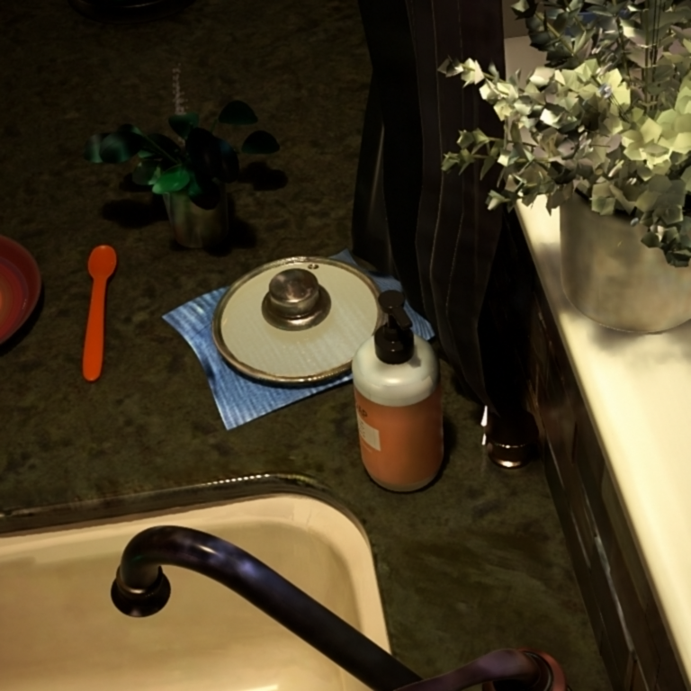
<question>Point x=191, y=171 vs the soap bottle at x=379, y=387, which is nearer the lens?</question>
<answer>soap bottle at x=379, y=387</answer>
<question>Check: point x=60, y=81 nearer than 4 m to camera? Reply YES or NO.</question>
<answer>YES</answer>
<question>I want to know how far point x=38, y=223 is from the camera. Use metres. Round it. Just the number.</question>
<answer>1.4</answer>
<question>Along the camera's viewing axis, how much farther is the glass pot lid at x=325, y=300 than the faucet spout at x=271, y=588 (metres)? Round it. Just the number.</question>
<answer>0.5</answer>
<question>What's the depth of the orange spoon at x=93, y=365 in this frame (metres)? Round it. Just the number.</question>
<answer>1.3</answer>
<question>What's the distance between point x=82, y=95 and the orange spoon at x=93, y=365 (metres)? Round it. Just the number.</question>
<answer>0.4</answer>
